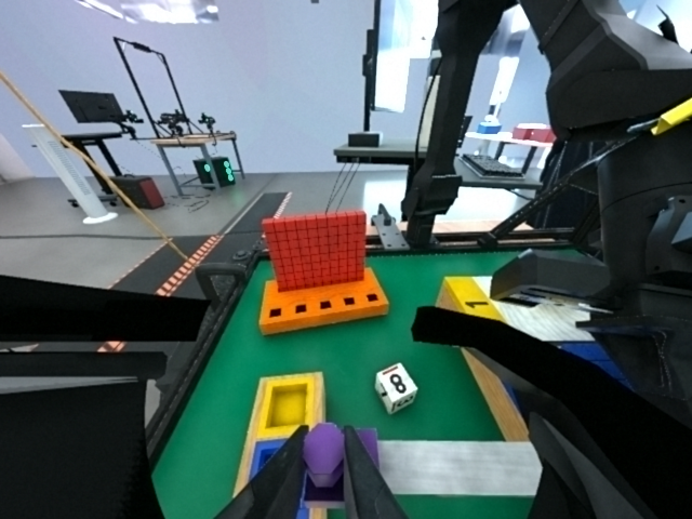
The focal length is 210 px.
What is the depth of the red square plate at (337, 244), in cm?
30.7
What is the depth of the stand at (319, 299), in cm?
31.5
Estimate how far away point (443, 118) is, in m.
0.336
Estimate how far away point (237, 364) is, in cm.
26.9
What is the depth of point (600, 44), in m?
0.156
